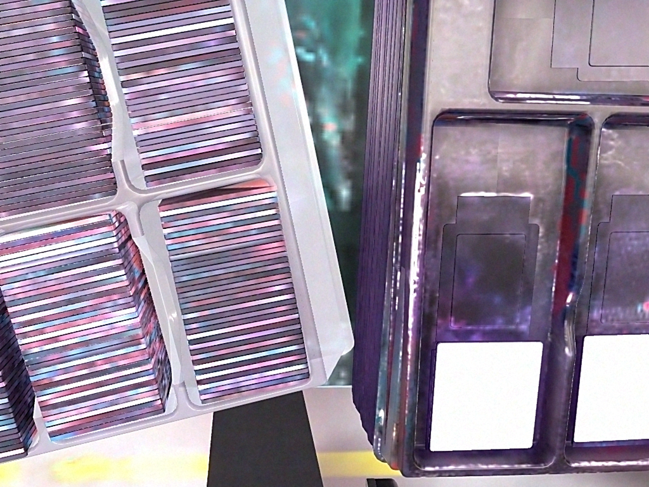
Question: I need the actual distance from point (x=188, y=331) to point (x=576, y=144), not the on-screen one. In mm, please.
Answer: 174 mm

Question: What's the distance from my viewpoint to point (x=476, y=155)? In mm, please.
Answer: 254 mm

Question: Is point (x=365, y=306) more remote from the camera than point (x=576, y=144)? True or false?
Answer: true

Question: Depth reading at point (x=92, y=364)? In mm, please.
Answer: 271 mm

Question: From where this photo was taken, how far away is point (x=188, y=331)? In mm, please.
Answer: 275 mm

